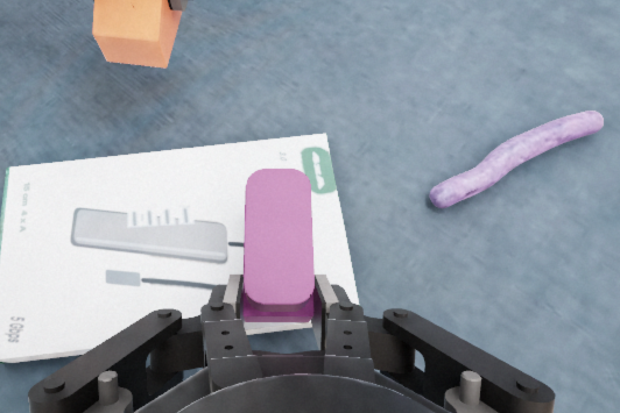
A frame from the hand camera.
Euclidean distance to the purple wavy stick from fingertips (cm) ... 18.2
